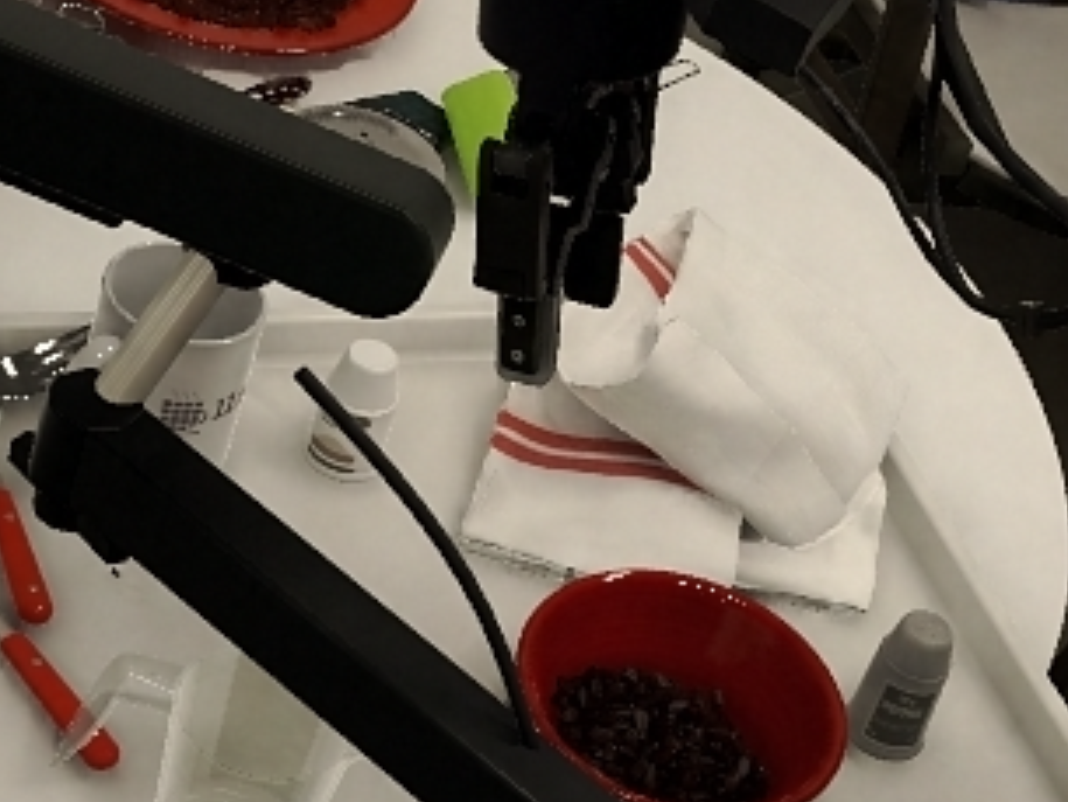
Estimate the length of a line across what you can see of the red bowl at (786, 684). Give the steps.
Physical size ≈ 16.3 cm
Edge pixels: (556, 590), (812, 800)
Size in the image = √((812 - 556)² + (800 - 590)²) = 331 px
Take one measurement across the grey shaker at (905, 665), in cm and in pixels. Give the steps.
Physical size ≈ 8.0 cm
Edge pixels: (873, 756), (925, 609)
Size in the image = √((925 - 873)² + (756 - 609)²) = 156 px
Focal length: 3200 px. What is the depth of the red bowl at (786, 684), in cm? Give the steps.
Depth = focal length · physical size / size in the image = 3200 · 16.3 / 331 = 157.6 cm
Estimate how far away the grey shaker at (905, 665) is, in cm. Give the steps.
Depth = focal length · physical size / size in the image = 3200 · 8.0 / 156 = 164.1 cm
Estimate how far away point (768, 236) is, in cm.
195.2
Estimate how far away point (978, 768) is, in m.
1.615
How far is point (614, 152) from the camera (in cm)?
122.1
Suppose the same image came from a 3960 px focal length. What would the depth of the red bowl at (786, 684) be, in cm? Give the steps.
Depth = focal length · physical size / size in the image = 3960 · 16.3 / 331 = 195.0 cm
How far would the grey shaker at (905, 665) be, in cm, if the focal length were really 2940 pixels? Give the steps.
Depth = focal length · physical size / size in the image = 2940 · 8.0 / 156 = 150.8 cm
